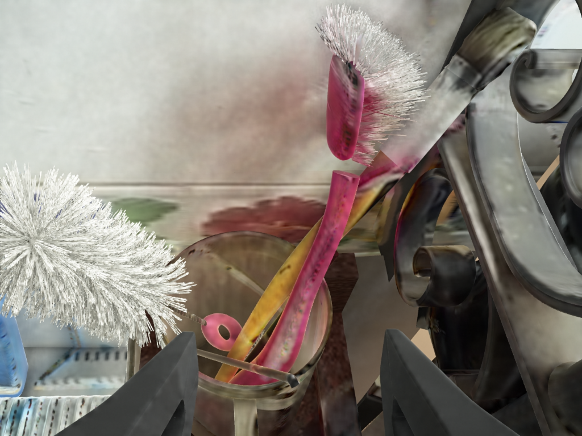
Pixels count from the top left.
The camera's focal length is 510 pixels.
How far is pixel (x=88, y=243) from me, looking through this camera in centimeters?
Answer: 17.3
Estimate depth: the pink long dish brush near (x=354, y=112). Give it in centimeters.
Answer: 21.8
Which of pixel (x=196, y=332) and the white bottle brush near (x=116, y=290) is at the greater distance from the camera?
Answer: pixel (x=196, y=332)
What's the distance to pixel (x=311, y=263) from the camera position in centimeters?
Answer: 26.1
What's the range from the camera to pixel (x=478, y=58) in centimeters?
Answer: 22.2
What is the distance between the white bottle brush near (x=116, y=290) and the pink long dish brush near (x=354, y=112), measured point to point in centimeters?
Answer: 12.5
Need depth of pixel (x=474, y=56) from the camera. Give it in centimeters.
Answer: 22.2
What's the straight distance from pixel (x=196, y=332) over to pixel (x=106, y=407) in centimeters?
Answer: 29.7
